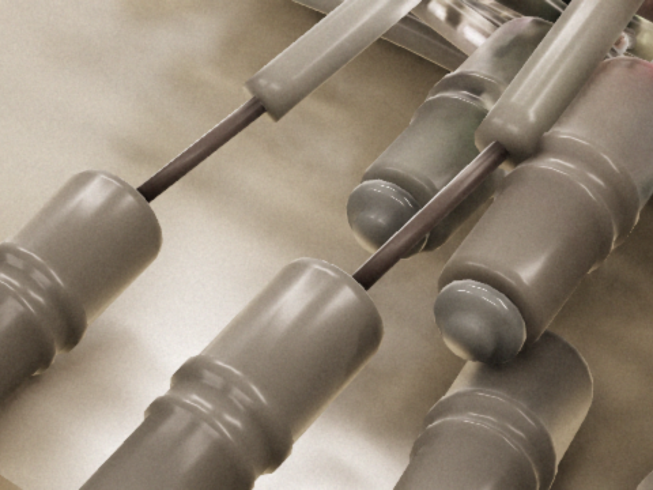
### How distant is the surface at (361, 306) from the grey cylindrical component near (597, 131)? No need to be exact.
5 cm

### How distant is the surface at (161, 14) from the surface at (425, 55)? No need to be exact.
7 cm

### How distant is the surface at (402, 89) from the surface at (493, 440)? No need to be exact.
15 cm

